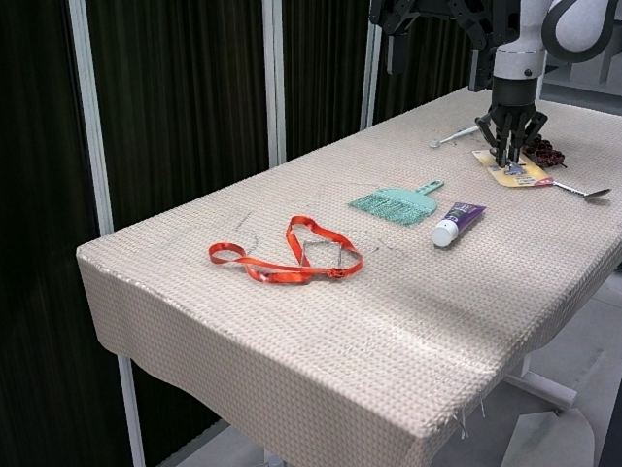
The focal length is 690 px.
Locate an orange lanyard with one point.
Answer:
(318, 259)

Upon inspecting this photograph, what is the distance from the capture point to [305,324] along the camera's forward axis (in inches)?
33.14

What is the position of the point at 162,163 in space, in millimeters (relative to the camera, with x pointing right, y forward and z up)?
(-254, 1173, 119)

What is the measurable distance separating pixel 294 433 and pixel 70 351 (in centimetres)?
48.2

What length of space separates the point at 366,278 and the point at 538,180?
46.8cm

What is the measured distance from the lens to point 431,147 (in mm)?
1394

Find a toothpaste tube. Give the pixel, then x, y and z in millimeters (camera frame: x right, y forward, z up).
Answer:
(468, 214), at (241, 1060, 29)

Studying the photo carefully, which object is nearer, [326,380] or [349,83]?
[326,380]

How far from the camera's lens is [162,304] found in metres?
0.900

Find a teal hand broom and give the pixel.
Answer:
(391, 203)

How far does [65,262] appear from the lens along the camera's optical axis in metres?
1.050

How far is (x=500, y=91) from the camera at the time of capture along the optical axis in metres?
1.205

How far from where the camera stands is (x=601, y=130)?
4.908 ft

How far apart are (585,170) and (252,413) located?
0.804m

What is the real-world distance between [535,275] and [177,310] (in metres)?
0.484

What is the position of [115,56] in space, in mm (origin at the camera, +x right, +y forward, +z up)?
(-293, 1023, 264)

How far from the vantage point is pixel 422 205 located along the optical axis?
1.131m

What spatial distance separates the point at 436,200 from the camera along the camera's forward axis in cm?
116.7

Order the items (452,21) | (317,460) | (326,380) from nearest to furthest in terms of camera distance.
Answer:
1. (326,380)
2. (317,460)
3. (452,21)

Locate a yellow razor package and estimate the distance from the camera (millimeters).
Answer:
(512,174), 1254 millimeters

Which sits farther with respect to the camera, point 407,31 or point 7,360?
point 407,31
